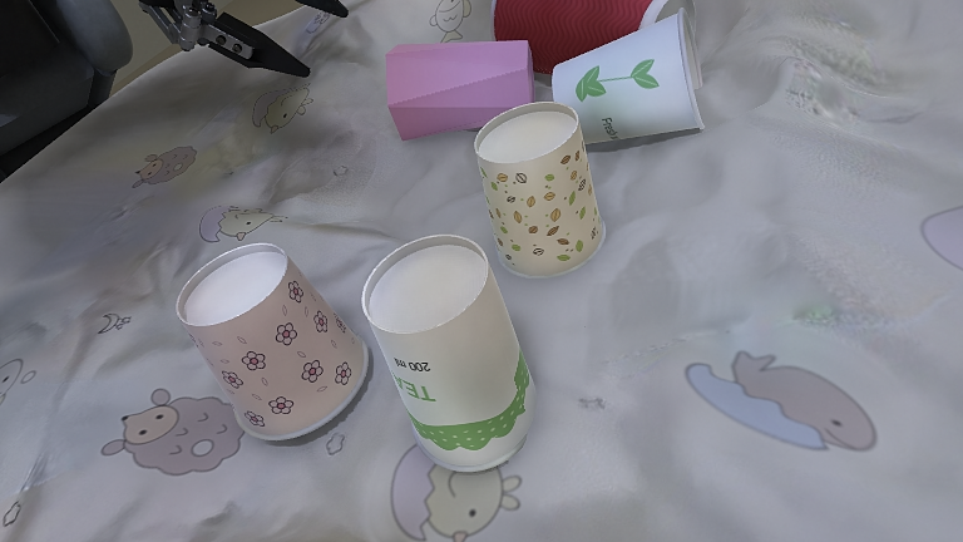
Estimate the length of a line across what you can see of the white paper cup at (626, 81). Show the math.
Actual size ≈ 5.8 cm
Opposite edges: (619, 39), (635, 136)
Size in pixels = √((635 − 619)² + (136 − 39)²) = 98 px
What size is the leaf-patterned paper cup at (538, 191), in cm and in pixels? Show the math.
Actual size ≈ 9.2 cm
Opposite edges: (517, 106), (559, 275)
Size in pixels = √((559 − 517)² + (275 − 106)²) = 174 px
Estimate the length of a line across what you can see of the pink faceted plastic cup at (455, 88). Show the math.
Actual size ≈ 10.5 cm
Opposite edges: (387, 93), (534, 84)
Size in pixels = √((534 − 387)² + (93 − 84)²) = 147 px
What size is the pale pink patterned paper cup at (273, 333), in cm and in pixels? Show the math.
Actual size ≈ 9.5 cm
Opposite edges: (228, 252), (324, 424)
Size in pixels = √((324 − 228)² + (424 − 252)²) = 197 px
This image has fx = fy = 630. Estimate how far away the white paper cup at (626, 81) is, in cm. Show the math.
Depth = focal length × actual size ÷ size in pixels = 630 × 5.8 ÷ 98 = 37.3 cm
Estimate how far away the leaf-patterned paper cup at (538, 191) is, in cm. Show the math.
Depth = focal length × actual size ÷ size in pixels = 630 × 9.2 ÷ 174 = 33.3 cm
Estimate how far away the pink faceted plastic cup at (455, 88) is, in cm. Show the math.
Depth = focal length × actual size ÷ size in pixels = 630 × 10.5 ÷ 147 = 45.0 cm
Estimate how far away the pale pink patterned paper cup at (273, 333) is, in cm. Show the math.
Depth = focal length × actual size ÷ size in pixels = 630 × 9.5 ÷ 197 = 30.4 cm
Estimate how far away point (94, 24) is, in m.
0.780
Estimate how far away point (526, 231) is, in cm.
31.9
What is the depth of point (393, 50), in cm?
44.7
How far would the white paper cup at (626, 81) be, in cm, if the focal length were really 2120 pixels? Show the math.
Depth = focal length × actual size ÷ size in pixels = 2120 × 5.8 ÷ 98 = 125.5 cm
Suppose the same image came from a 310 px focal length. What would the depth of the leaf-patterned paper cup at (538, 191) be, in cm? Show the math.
Depth = focal length × actual size ÷ size in pixels = 310 × 9.2 ÷ 174 = 16.4 cm
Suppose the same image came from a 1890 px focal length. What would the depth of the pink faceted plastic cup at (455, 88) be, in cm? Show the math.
Depth = focal length × actual size ÷ size in pixels = 1890 × 10.5 ÷ 147 = 135.0 cm
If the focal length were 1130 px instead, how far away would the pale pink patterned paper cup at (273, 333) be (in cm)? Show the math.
Depth = focal length × actual size ÷ size in pixels = 1130 × 9.5 ÷ 197 = 54.5 cm
